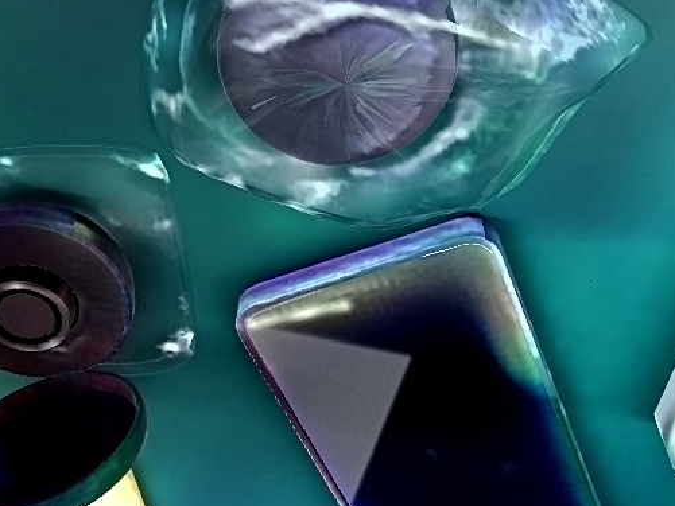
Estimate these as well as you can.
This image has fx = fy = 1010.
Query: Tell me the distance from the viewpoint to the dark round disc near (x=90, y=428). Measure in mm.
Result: Looks like 280 mm.
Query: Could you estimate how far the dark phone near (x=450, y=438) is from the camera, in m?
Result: Approximately 0.31 m.
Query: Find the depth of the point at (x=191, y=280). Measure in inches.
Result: 11 in from the camera.
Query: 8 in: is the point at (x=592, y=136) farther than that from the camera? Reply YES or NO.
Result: YES
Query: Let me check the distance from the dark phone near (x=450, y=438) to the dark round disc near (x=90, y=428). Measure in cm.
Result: About 11 cm apart.
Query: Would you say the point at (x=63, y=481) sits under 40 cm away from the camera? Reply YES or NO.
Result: YES
